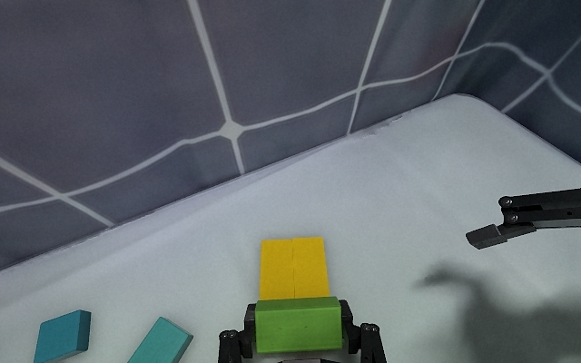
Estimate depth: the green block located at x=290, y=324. I'd estimate 17.1 cm.
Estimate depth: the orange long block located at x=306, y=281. I'd estimate 22.0 cm.
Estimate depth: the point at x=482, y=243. I'd estimate 15.8 cm.
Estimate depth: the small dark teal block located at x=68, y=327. I'd estimate 20.1 cm.
